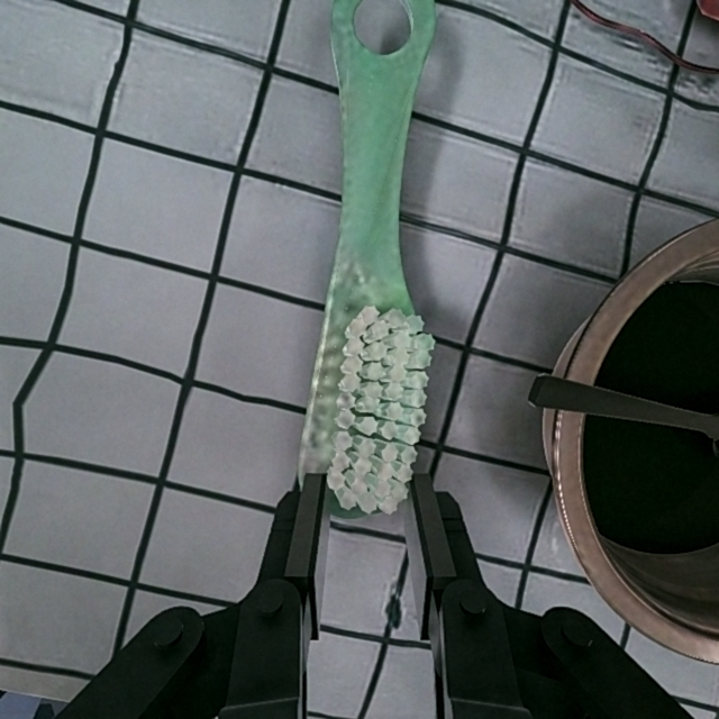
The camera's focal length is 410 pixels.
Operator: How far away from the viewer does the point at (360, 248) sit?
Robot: 12.2 cm.
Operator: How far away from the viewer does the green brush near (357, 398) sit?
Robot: 12.5 cm.
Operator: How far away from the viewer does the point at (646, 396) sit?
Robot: 14.9 cm.
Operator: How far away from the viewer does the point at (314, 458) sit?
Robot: 12.7 cm.
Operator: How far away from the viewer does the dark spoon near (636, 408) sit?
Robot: 11.7 cm.
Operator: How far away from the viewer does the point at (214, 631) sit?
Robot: 8.2 cm.
